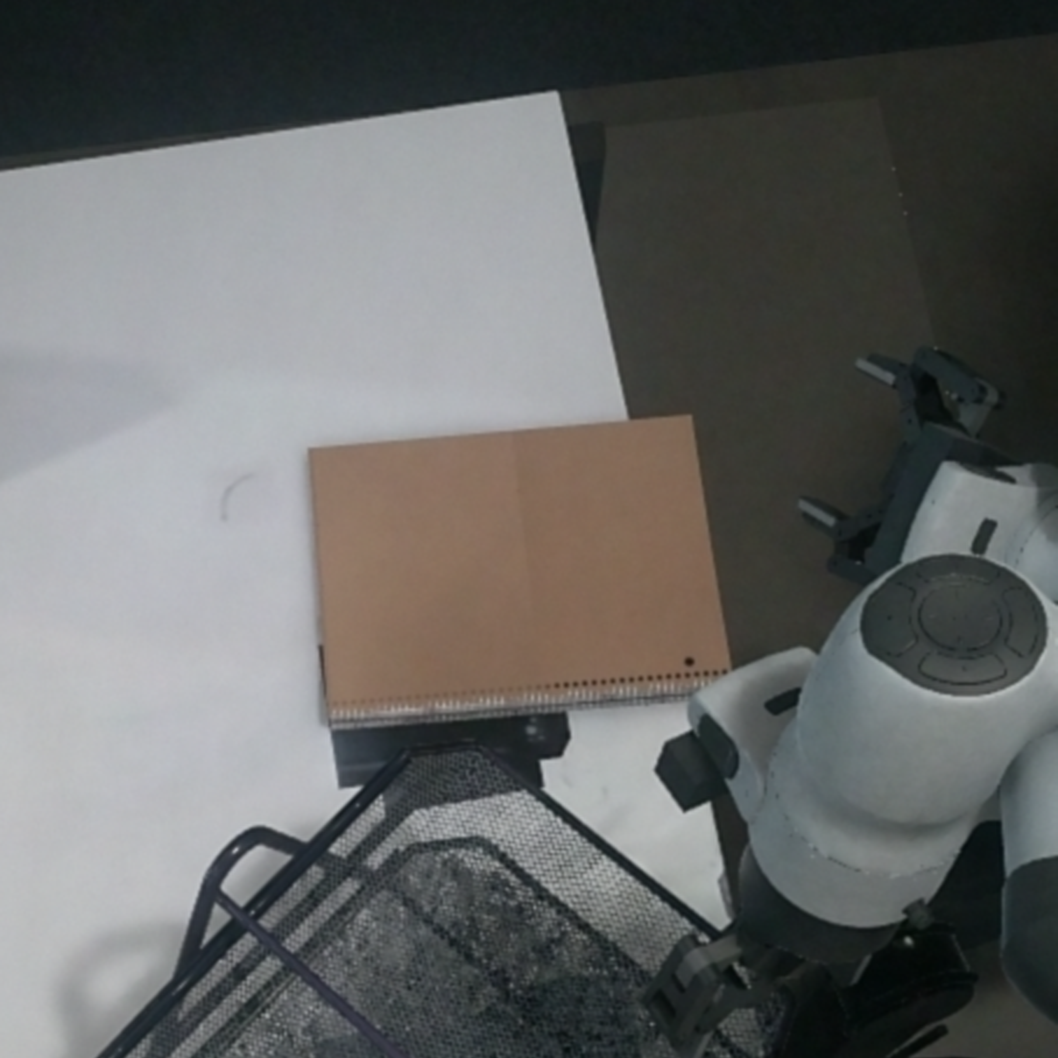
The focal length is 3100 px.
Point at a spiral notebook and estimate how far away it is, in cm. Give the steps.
Location: (425, 560)
Endpoints: (319, 589), (712, 556)
Size in the image = sqrt((712 - 319)^2 + (589 - 556)^2) = 394 px
Actual size: about 25.3 cm
Distance from the camera = focal length * actual size / size in the image = 3100 * 25.3 / 394 = 199.1 cm
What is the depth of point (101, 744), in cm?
197.4
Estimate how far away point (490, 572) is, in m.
1.996
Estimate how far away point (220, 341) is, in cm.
211.7
